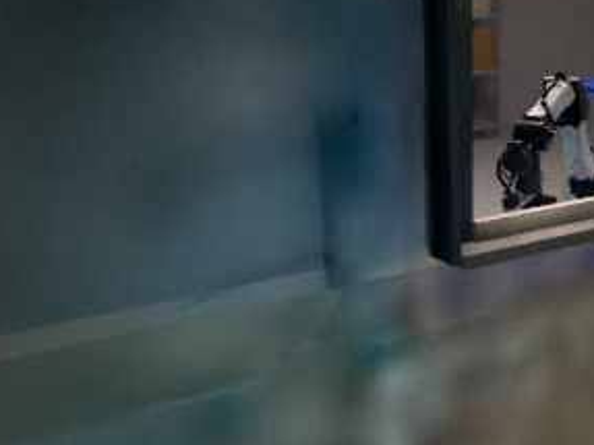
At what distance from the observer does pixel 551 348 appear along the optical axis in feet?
7.915

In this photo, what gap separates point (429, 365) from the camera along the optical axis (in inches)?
89.78

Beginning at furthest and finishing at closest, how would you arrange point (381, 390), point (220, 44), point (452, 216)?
1. point (381, 390)
2. point (452, 216)
3. point (220, 44)

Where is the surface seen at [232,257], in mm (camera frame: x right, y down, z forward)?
(-116, 65, 2006)

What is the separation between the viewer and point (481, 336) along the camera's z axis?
2.322 metres

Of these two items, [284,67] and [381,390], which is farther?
[381,390]

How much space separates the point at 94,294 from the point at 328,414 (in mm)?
568

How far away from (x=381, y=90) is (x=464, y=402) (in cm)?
74.2

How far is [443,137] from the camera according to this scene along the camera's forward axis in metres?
2.060

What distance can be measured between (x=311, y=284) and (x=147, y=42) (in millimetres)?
553

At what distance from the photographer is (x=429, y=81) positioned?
6.701 ft

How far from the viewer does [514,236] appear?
220.4 cm

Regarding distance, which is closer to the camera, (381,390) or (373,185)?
(373,185)

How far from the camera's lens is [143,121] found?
1886 mm

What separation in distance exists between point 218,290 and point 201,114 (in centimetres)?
32.6

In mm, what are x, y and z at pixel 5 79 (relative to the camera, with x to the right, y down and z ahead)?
(-458, -226, 1783)

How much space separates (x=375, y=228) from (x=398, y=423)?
45.2 centimetres

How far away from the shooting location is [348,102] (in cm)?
203.6

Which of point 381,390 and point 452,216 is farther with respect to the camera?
point 381,390

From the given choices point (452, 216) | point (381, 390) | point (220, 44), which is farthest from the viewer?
point (381, 390)

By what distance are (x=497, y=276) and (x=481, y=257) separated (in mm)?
209

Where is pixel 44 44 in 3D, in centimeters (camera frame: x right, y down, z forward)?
(-40.1, -28.5, 179.5)

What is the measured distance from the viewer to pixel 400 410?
2274mm
